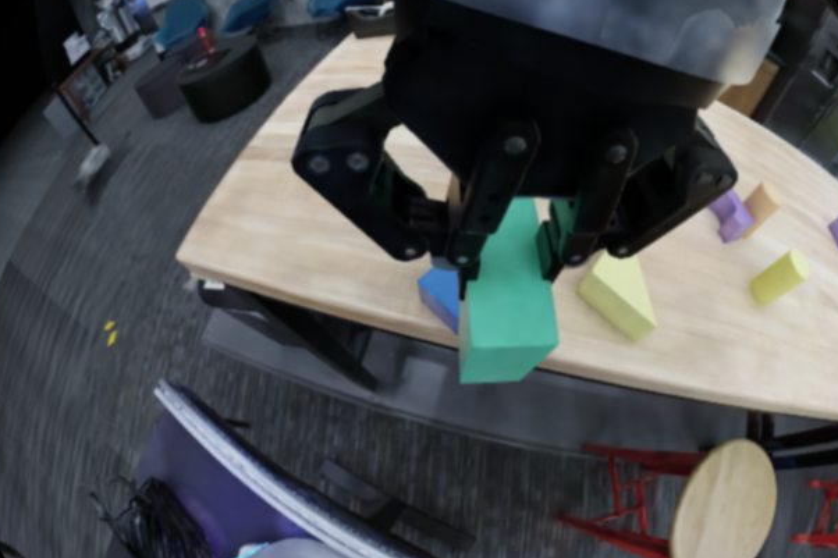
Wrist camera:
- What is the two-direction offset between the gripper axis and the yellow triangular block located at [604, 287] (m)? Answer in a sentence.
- The gripper should go 0.104 m to the right and 0.037 m up.
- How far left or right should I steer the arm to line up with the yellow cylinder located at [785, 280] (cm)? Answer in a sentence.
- To line the gripper up with the yellow cylinder located at [785, 280], it needs to move 34.3 cm to the right.
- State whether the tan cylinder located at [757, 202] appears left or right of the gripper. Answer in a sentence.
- Relative to the end effector, the tan cylinder located at [757, 202] falls on the right.
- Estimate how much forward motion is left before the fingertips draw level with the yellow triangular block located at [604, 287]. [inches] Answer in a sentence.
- In the pointing direction, the distance still to close between the jaws and the yellow triangular block located at [604, 287] is 3.2 in.
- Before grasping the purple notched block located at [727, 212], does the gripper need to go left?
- no
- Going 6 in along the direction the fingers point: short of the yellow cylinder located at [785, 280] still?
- no
